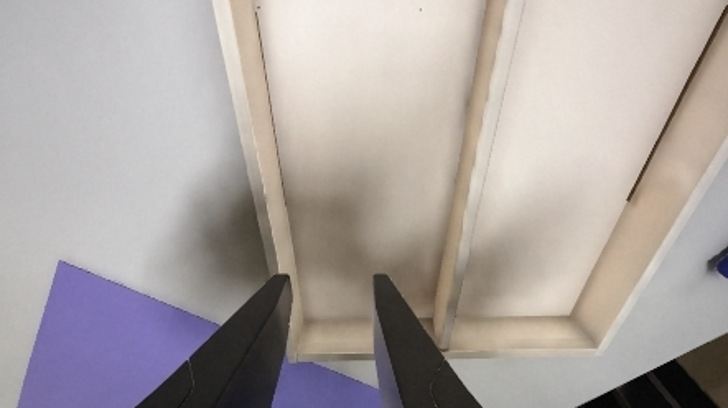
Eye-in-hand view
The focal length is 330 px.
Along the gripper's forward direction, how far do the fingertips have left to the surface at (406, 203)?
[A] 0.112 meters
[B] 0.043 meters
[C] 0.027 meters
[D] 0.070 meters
[D] 0.070 meters
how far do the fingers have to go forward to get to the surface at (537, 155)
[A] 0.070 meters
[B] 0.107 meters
[A] 0.070 meters
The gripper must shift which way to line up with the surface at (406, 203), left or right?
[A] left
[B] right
[B] right
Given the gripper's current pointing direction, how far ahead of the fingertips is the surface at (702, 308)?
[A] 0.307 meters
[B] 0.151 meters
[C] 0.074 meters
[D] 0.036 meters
[C] 0.074 meters
